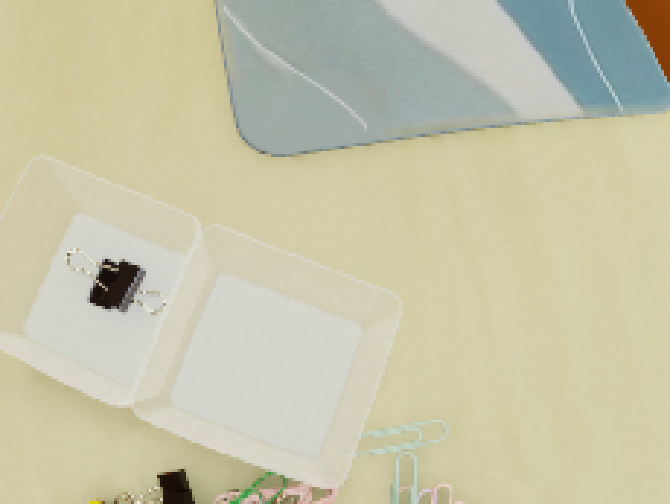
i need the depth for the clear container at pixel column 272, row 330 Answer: 21.8cm.
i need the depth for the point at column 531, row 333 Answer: 23.7cm.
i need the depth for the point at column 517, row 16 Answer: 29.3cm.
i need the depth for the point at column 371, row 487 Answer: 20.7cm.
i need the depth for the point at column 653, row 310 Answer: 25.2cm.
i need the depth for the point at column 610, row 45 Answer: 30.2cm.
